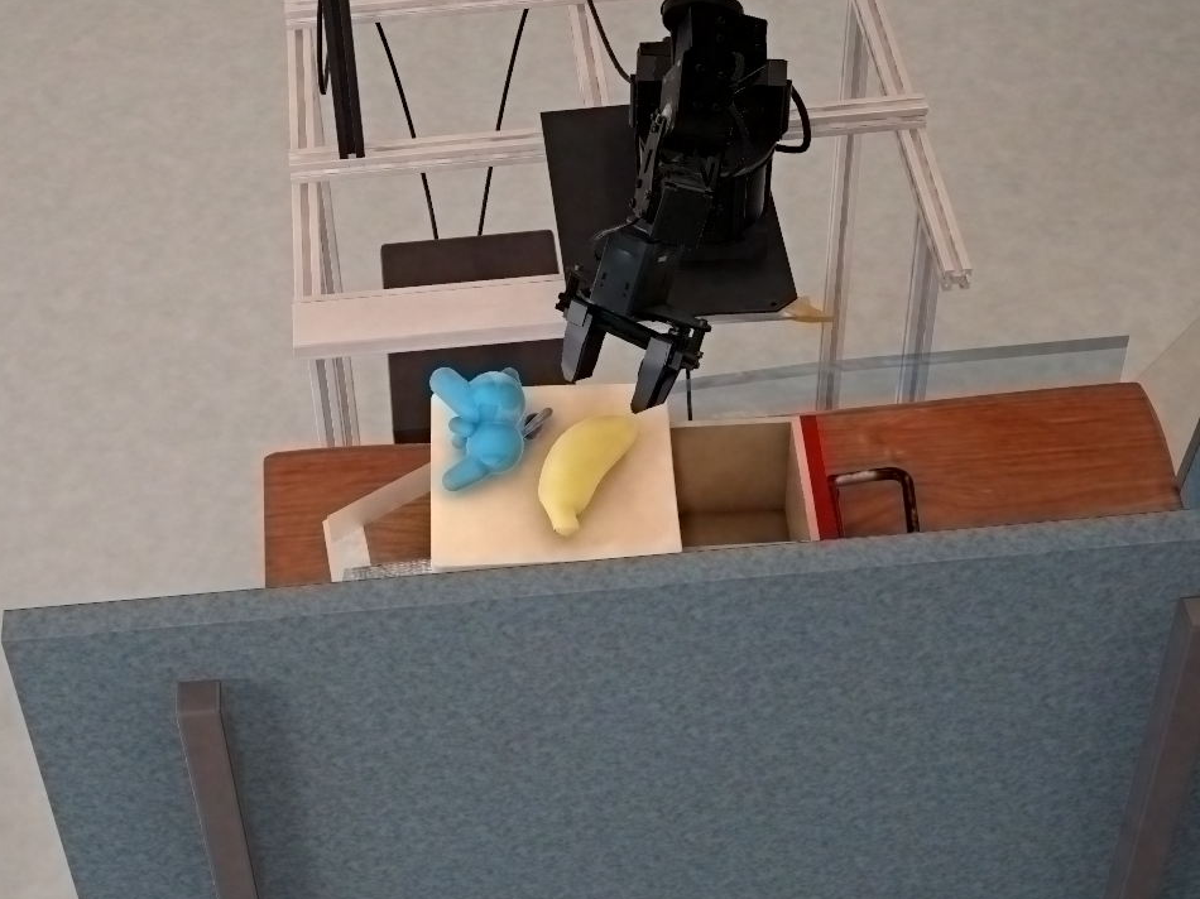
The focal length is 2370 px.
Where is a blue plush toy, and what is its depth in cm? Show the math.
Position in the image: (478, 429)
Edges: (488, 372), (501, 473)
Size in the image = √((501 - 488)² + (473 - 372)²) = 102 px
Real size ≈ 6.2 cm
Distance from the camera = focal length × real size / size in the image = 2370 × 6.2 / 102 = 144.1 cm
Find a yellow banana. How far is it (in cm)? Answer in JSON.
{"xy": [581, 452], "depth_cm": 143.2}
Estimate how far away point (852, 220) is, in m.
2.191
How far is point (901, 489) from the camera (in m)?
1.571
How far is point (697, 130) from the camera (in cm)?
135.3
